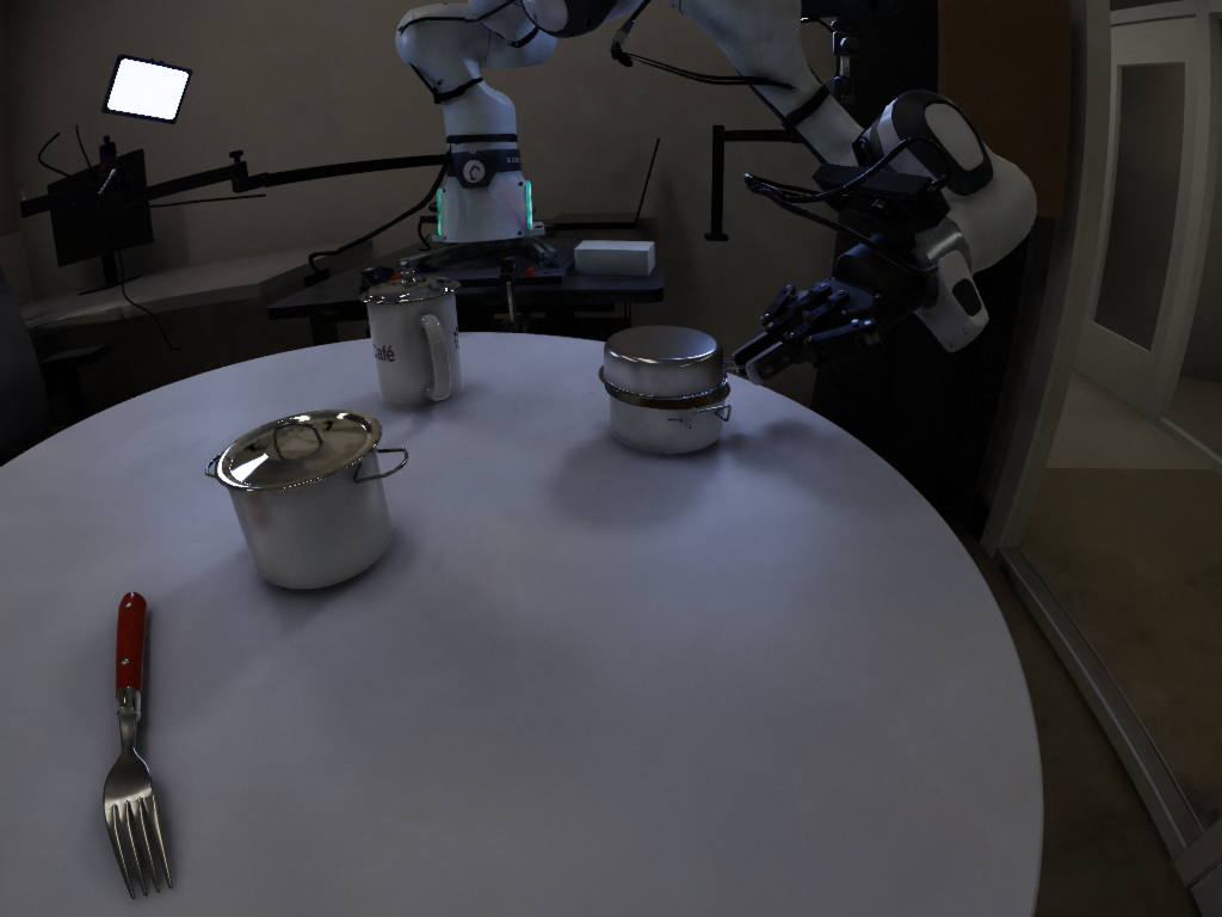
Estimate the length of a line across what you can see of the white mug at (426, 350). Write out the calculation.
Actual size ≈ 7.9 cm
Edge pixels: (374, 358), (459, 346)
Size in pixels = √((459 - 374)² + (358 - 346)²) = 86 px
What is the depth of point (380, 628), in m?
0.280
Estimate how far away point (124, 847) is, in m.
0.150
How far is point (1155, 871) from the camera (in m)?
0.593
